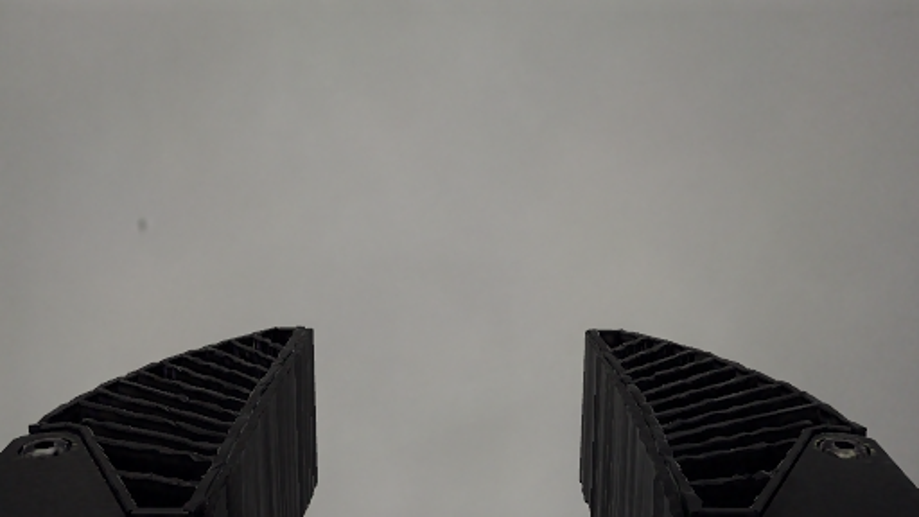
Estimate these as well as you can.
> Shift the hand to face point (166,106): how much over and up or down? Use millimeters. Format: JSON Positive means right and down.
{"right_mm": -111, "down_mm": -25}
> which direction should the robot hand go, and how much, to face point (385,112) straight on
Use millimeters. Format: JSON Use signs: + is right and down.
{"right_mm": -24, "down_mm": -26}
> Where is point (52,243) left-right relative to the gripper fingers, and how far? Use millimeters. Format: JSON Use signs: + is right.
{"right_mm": -142}
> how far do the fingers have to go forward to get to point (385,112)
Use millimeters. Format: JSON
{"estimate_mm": 206}
